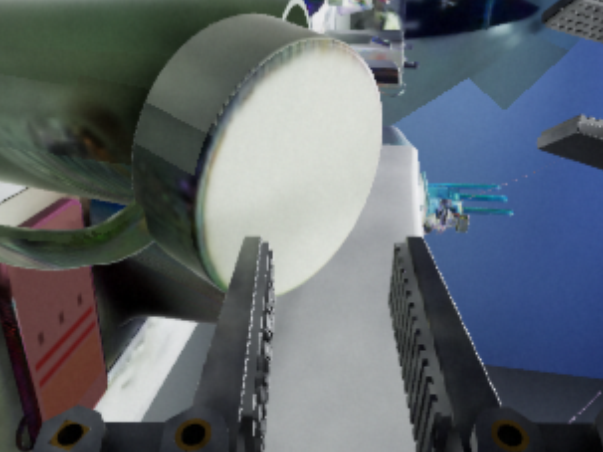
### How far is the surface at (152,220) from me, looking through this camera in cm? Answer in JSON.
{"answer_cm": 16.3}

### How far is the green mug seen at (64,94) from me, looking through this camera in cm? Answer in JSON.
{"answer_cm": 18.0}

### How far is the surface at (217,218) from me, looking through this camera in cm? Answer in JSON.
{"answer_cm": 15.5}

### How far is the surface at (518,433) from me, looking through this camera in cm? Answer in JSON.
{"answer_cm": 8.7}

